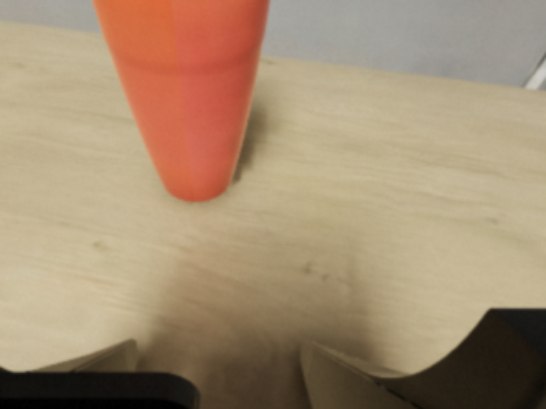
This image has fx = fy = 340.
Give the along-axis distance from the fingertip plane to the red cup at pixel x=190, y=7. In millimeters, please. About 32 millimetres.
With respect to the gripper, is the spot at pixel x=362, y=88 located on the left or on the right? Right.
Based on this wrist cam shot, is the spot at pixel x=363, y=319 left of where the TCP is now? No.
